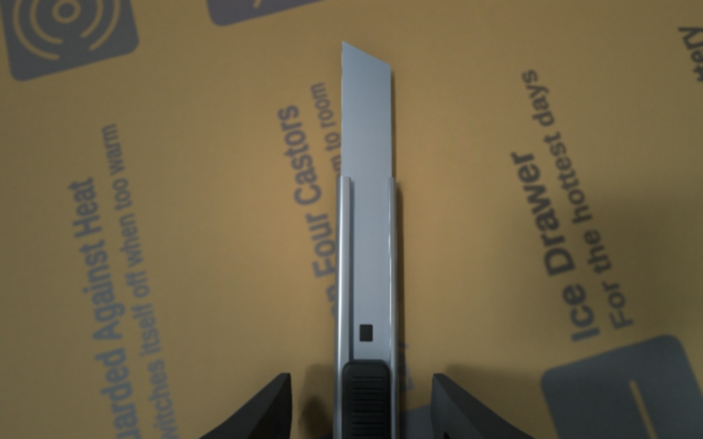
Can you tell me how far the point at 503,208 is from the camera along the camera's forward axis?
124 millimetres

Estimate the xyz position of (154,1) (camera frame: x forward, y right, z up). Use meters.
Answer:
(0.137, -0.070, 0.077)

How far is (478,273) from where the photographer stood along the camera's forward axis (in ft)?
0.397

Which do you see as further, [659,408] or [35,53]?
[35,53]

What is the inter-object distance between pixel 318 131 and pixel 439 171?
0.042 m

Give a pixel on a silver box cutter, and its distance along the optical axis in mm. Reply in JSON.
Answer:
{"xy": [377, 258], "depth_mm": 119}

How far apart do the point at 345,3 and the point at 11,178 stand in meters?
0.127

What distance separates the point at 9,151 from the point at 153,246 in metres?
0.060

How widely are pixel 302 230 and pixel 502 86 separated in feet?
0.271

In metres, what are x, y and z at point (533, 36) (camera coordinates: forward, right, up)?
(0.133, 0.063, 0.063)

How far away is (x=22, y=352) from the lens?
0.391ft

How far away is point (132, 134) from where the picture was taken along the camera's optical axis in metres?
0.130

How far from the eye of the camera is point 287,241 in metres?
0.123

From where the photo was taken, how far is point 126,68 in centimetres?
13.3

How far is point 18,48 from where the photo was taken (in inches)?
5.32

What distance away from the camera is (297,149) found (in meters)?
0.128
